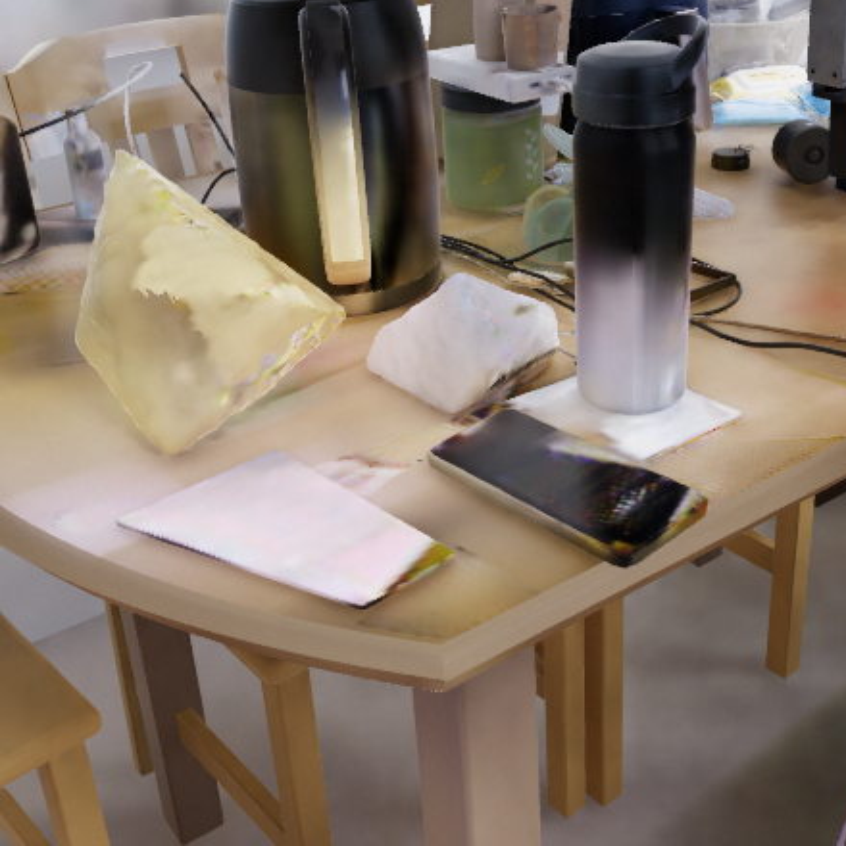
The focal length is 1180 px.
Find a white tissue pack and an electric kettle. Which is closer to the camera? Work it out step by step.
White tissue pack: pixel (450, 325), depth ≈ 74.7 cm
Electric kettle: pixel (308, 160), depth ≈ 83.8 cm
Comparison: 74.7 < 83.8
Answer: white tissue pack
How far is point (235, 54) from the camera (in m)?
0.837
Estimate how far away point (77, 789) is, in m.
0.982
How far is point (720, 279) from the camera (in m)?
0.910
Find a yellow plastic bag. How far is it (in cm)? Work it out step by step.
Location: (208, 289)
Edge pixels: (113, 393), (234, 228)
Span in pixels = √((234 − 113)² + (393 − 228)²) = 205 px
Physical span ≈ 12.4 cm
Depth = focal length × physical span ÷ span in pixels = 1180 × 12.4 ÷ 205 = 71.4 cm
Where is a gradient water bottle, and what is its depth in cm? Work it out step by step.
Location: (641, 358)
Edge pixels: (633, 126), (638, 415)
Span in pixels = √((638 − 633)² + (415 − 126)²) = 289 px
Physical span ≈ 17.8 cm
Depth = focal length × physical span ÷ span in pixels = 1180 × 17.8 ÷ 289 = 72.7 cm
